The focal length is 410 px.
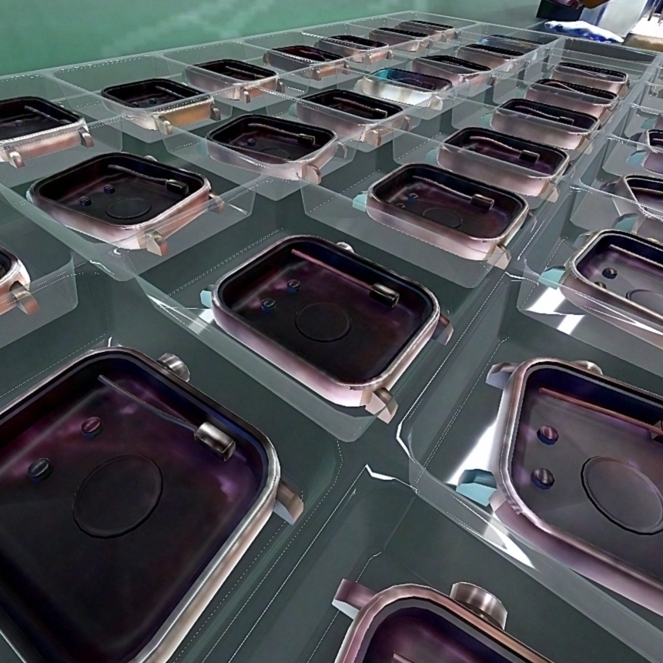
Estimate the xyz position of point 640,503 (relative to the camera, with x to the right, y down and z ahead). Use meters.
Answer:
(0.051, 0.029, 0.071)

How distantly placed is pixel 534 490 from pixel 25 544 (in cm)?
7.9

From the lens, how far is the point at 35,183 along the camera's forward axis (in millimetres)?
112

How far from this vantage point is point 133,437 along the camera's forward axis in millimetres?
70

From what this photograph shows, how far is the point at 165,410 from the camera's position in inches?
2.89

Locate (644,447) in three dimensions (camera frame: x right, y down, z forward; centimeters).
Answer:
(5.8, 2.1, 7.9)

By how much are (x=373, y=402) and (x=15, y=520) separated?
0.059 m

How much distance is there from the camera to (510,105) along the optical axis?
0.211 metres

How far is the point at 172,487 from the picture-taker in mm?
65

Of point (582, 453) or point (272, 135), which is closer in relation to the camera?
point (582, 453)

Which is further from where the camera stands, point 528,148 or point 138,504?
point 528,148

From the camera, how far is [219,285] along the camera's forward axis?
0.289 ft

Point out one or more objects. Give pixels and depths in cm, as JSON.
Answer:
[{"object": "watch case", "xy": [573, 1], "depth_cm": 38.5}]

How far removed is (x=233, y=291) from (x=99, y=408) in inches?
1.45

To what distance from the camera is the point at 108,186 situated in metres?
0.126

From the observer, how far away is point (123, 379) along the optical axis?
7.6 cm

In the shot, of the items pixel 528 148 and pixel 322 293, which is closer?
pixel 322 293
